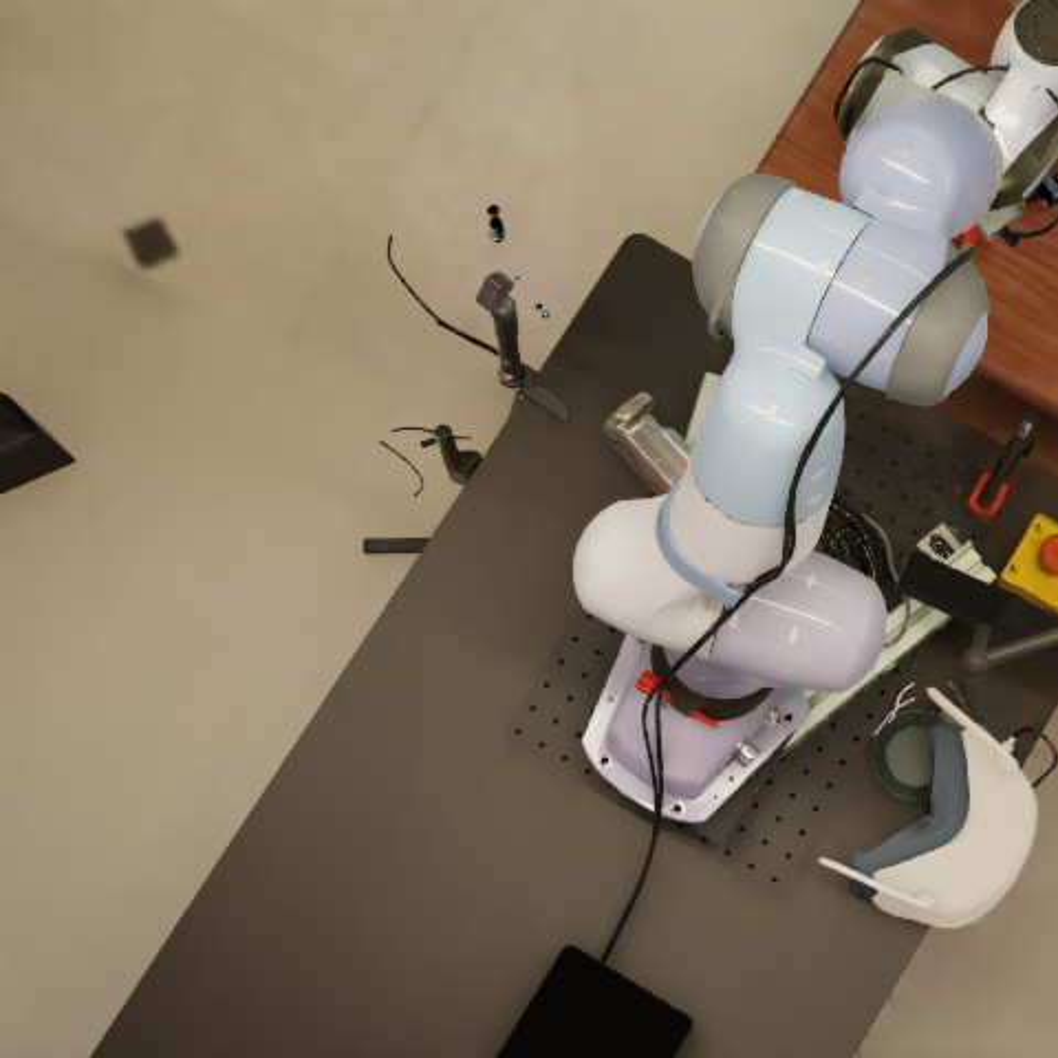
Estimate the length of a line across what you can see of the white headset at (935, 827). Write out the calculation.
Actual size ≈ 19.5 cm
Endpoints: (892, 914), (985, 729)
Size in the image = √((985 - 892)² + (914 - 729)²) = 207 px
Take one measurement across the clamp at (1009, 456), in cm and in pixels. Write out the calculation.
Actual size ≈ 10.7 cm
Endpoints: (978, 513), (1033, 416)
Size in the image = √((1033 - 978)² + (513 - 416)²) = 112 px
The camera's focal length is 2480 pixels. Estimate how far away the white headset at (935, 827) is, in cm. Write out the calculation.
Distance = focal length × actual size / size in the image = 2480 × 19.5 / 207 = 233.6 cm
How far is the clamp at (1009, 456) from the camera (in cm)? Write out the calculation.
Distance = focal length × actual size / size in the image = 2480 × 10.7 / 112 = 236.9 cm
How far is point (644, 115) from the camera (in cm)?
325.7
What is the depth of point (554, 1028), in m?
2.252
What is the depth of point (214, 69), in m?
3.236
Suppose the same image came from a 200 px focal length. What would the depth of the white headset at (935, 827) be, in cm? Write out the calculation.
Distance = focal length × actual size / size in the image = 200 × 19.5 / 207 = 18.8 cm
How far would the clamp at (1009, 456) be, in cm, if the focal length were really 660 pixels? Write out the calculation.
Distance = focal length × actual size / size in the image = 660 × 10.7 / 112 = 63.1 cm
